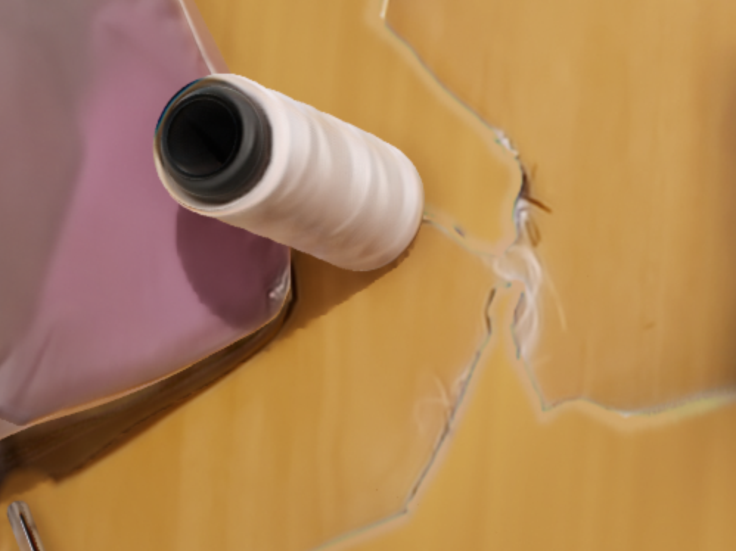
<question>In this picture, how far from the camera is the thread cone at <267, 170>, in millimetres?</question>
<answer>232</answer>
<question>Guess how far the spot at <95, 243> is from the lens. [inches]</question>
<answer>11</answer>
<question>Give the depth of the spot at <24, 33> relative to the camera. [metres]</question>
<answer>0.26</answer>
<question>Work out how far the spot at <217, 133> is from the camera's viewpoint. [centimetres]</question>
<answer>26</answer>
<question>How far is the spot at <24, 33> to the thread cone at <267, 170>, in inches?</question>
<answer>3</answer>
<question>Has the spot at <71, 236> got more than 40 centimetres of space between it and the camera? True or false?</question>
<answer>False.</answer>
